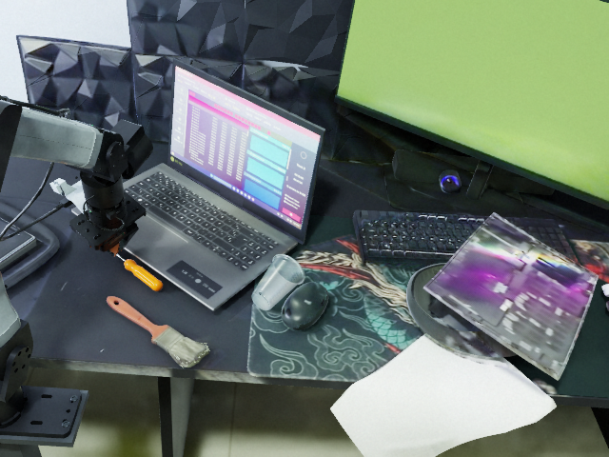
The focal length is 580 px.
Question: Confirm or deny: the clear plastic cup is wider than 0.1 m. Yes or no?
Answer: No

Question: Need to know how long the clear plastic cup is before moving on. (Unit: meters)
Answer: 0.100 m

